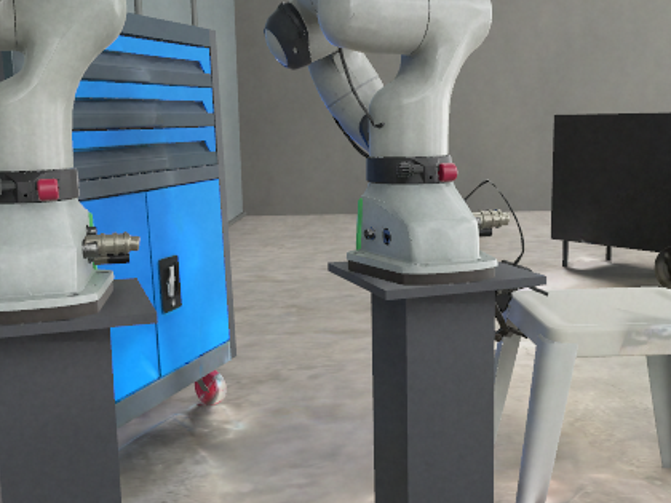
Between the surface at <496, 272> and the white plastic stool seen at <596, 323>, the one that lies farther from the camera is the white plastic stool seen at <596, 323>.
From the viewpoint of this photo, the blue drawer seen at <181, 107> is 2.1m away.
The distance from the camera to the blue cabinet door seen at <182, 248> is 2.1m.
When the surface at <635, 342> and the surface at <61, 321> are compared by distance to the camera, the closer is the surface at <61, 321>.
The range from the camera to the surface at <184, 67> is 2.1m.
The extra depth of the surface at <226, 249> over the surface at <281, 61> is 0.9m.
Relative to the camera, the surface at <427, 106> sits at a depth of 1.1m.
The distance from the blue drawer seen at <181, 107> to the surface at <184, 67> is 0.1m.
